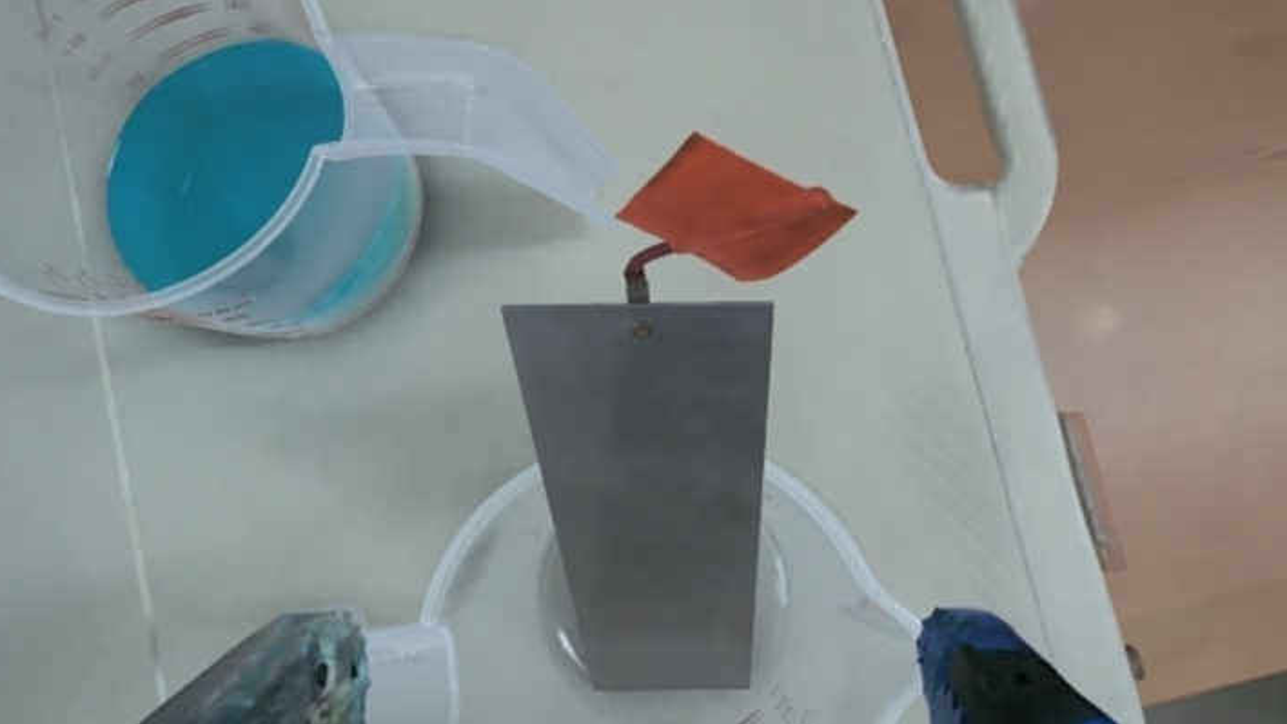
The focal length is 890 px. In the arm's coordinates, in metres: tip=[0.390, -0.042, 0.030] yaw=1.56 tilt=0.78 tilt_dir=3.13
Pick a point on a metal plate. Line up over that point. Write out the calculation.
Metal plate: pixel (688, 481)
Going straight down, the gripper lands at: (669, 528)
Offset right in the image ≈ 0.004 m
Offset up in the image ≈ 0.011 m
Image right, in the arm's axes = (cos(yaw), sin(yaw)) = (cos(1.56), sin(1.56)) = (0.011, 1.000)
Image up, in the arm's axes = (-sin(yaw), cos(yaw)) = (-1.000, 0.011)
Move = offset right × image right + offset up × image up = 0.004 × (0.011, 1.000) + 0.011 × (-1.000, 0.011) = (-0.011, 0.004) m
New position = tip + move = (0.390, -0.042) + (-0.011, 0.004) = (0.379, -0.038) m
Distance to move = √((-0.011)² + 0.004²) = 0.012 m
Lined up before moving (within 0.02 m)? 0.012 < 0.02, so yes
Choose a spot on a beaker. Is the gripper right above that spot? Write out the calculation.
Beaker: pixel (55, 173)
Going straight down, the gripper lands at: (669, 528)
Offset right in the image ≈ -0.154 m
Offset up in the image ≈ 0.084 m
Image right, in the arm's axes = (cos(yaw), sin(yaw)) = (cos(1.56), sin(1.56)) = (0.011, 1.000)
Image up, in the arm's axes = (-sin(yaw), cos(yaw)) = (-1.000, 0.011)
Move = offset right × image right + offset up × image up = -0.154 × (0.011, 1.000) + 0.084 × (-1.000, 0.011) = (-0.086, -0.153) m
New position = tip + move = (0.390, -0.042) + (-0.086, -0.153) = (0.304, -0.195) m
Distance to move = √((-0.086)² + (-0.153)²) = 0.176 m
Lined up (within 0.02 m)? 0.176 ≥ 0.02, so no
